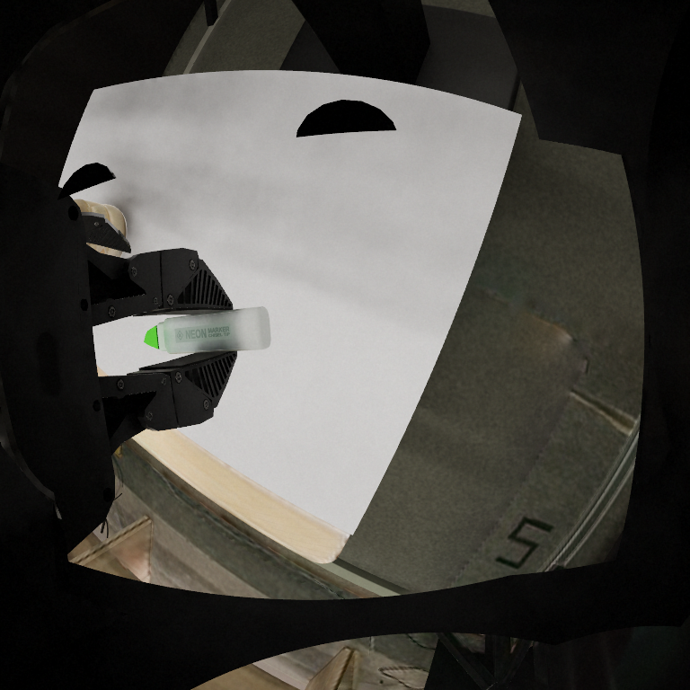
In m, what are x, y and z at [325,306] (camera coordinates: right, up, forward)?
(-0.020, 0.039, 0.355)

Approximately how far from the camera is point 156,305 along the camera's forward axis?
122 millimetres

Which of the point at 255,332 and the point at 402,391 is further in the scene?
the point at 402,391

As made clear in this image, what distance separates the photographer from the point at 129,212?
0.44 meters

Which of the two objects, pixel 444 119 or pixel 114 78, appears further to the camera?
pixel 114 78

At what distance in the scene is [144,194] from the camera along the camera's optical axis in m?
0.43

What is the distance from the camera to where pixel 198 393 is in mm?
153

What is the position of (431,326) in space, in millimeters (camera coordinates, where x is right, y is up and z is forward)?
(81, 17, 324)

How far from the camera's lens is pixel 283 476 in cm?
39.6

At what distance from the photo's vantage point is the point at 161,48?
106.7 centimetres

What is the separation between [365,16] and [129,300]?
56.9cm

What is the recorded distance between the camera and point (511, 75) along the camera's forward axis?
53.0 centimetres

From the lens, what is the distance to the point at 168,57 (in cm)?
113.4

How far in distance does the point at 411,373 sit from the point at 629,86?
333 mm

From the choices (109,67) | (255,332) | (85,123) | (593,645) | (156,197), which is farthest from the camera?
(109,67)

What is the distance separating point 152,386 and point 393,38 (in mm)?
634

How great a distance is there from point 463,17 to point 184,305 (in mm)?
907
